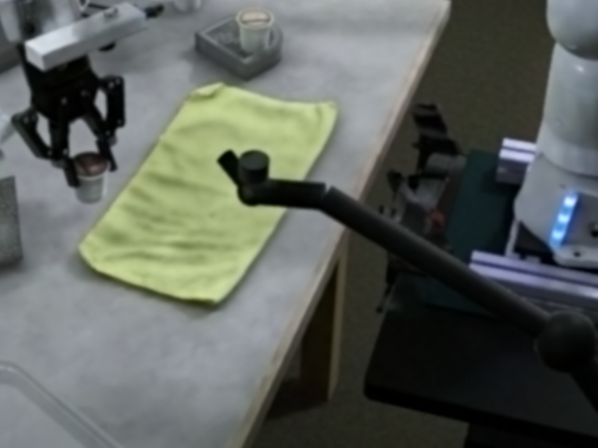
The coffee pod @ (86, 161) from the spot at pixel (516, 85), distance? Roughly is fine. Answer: roughly 1.8 m
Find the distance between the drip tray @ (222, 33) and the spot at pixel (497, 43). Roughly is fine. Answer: roughly 1.5 m
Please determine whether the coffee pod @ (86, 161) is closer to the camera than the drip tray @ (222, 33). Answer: yes
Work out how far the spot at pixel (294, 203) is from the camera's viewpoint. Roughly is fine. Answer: roughly 1.4 m
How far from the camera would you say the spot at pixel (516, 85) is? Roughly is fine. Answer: roughly 3.4 m
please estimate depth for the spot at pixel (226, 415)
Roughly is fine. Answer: roughly 1.6 m
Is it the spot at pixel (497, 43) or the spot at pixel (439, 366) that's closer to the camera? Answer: the spot at pixel (439, 366)
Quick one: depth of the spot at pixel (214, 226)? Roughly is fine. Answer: roughly 1.8 m
